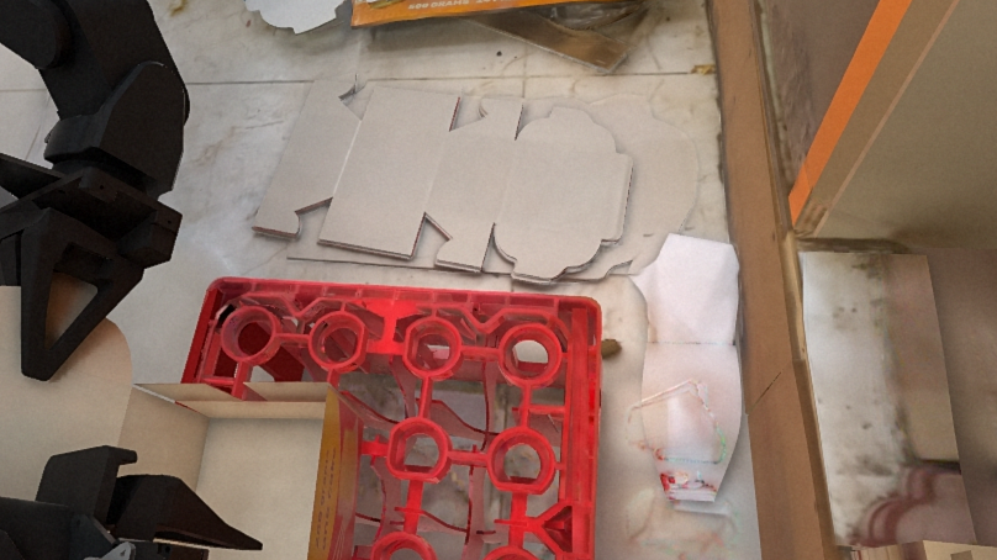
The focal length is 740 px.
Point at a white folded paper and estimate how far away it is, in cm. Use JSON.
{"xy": [690, 434], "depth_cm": 63.8}
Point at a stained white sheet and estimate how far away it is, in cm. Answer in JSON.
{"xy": [884, 336], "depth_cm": 48.8}
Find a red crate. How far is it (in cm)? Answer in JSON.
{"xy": [246, 308], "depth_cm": 54.2}
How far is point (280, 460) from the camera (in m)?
0.480
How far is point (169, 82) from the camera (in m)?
0.479
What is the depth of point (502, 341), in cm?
49.8
